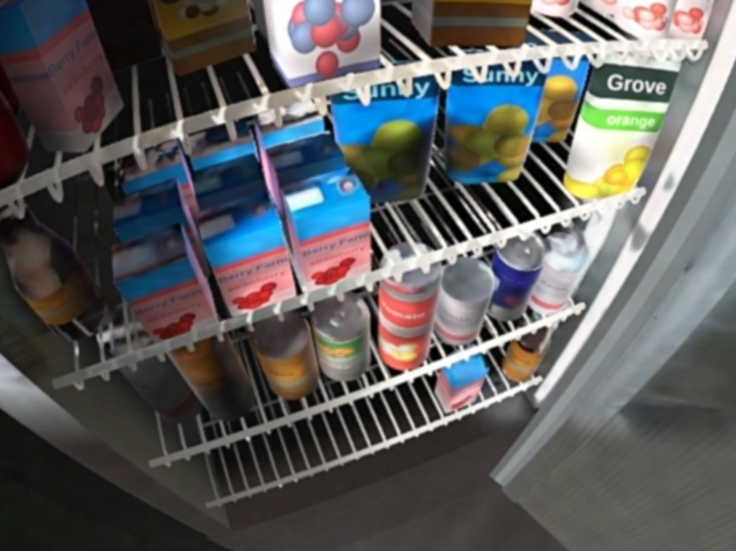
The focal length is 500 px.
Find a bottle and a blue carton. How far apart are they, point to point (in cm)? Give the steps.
Bottle: at (80, 303), depth ~ 30.1 cm
Blue carton: at (315, 220), depth ~ 28.3 cm
Difference in the image plane ~ 16.7 cm
Depth difference = 30.1 - 28.3 = 1.8 cm
Straight-line distance = sqrt(difference in the image plane**2 + depth difference**2) = sqrt(16.7**2 + 1.8**2) = 16.8 cm
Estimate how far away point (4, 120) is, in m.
0.176
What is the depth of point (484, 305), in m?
0.451
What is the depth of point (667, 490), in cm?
57.0
